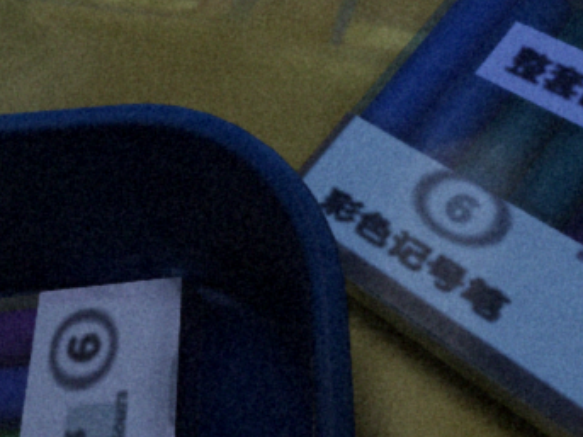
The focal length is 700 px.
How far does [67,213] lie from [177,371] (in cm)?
4.6

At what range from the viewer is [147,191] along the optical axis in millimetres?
161

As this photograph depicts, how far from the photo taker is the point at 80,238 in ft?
0.588

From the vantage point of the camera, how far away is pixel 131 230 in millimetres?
174

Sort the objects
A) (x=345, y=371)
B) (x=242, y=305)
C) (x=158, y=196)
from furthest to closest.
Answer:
1. (x=242, y=305)
2. (x=158, y=196)
3. (x=345, y=371)

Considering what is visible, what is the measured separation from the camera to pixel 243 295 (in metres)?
0.183

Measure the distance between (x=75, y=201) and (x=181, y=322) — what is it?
3.8 cm

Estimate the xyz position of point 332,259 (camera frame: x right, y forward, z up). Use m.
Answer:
(0.007, 0.122, -0.007)

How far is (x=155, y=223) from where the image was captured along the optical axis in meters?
0.171

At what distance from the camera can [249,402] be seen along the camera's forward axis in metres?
0.176

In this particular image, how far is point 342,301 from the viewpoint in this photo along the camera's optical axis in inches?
4.71

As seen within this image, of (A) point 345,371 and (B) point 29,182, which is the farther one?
(B) point 29,182

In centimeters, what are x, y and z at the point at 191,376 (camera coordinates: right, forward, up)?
(-2.4, 17.4, -3.9)

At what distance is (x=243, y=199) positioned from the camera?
0.481 feet

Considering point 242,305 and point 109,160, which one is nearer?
point 109,160

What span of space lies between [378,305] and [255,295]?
31mm

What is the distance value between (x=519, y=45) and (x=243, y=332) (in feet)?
0.342

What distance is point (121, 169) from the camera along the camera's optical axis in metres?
0.156

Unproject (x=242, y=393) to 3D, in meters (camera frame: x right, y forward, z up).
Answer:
(-0.012, 0.177, -0.043)

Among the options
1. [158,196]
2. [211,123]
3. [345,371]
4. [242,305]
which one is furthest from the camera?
[242,305]

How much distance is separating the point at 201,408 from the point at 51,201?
0.063 meters

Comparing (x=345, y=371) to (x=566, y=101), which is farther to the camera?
(x=566, y=101)

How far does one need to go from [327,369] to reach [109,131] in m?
0.069
